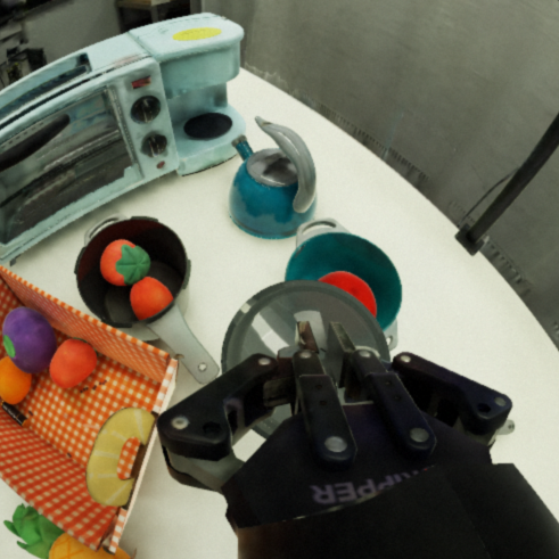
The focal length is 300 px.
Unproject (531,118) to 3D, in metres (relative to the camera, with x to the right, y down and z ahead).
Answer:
(0.628, -0.396, 0.483)

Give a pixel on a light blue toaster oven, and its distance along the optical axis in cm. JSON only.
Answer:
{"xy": [134, 114], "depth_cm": 28.4}

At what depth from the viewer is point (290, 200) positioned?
34.7cm

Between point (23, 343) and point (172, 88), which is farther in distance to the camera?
point (172, 88)

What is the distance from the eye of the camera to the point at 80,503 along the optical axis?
0.167 metres

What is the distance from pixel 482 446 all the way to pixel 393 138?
1.019 meters

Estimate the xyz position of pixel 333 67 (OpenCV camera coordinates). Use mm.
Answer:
(188, -733, 851)

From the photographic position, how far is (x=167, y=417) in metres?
0.082

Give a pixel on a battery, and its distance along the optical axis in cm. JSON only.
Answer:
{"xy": [14, 411], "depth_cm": 22.7}

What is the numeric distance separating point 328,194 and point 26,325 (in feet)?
1.408

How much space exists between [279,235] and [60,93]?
326 millimetres

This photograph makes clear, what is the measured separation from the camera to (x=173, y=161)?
0.380 meters

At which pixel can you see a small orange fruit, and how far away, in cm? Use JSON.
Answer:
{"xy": [5, 380], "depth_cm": 21.7}

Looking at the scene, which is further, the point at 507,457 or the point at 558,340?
the point at 558,340

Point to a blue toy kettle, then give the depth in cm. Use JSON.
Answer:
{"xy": [284, 221], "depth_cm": 36.1}

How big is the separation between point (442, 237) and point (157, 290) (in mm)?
403

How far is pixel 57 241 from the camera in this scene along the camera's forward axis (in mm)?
363

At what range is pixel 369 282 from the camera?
1.089ft

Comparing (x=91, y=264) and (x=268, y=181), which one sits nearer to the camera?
(x=91, y=264)

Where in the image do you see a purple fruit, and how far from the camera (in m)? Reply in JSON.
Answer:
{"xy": [32, 335], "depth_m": 0.231}

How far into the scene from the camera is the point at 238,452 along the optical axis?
10.46 inches

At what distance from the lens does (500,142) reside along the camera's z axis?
603mm
